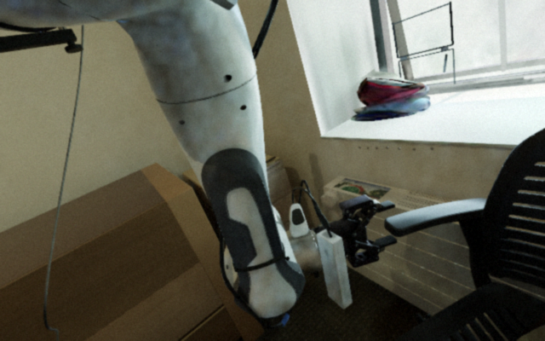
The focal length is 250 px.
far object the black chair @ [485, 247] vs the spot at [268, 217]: the black chair @ [485, 247]
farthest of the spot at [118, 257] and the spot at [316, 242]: the spot at [118, 257]
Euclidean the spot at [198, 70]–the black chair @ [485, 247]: 63.3 centimetres
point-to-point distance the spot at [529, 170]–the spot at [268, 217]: 47.7 centimetres
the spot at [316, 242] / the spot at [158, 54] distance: 38.5 centimetres
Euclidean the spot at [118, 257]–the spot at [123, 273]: 5.6 centimetres
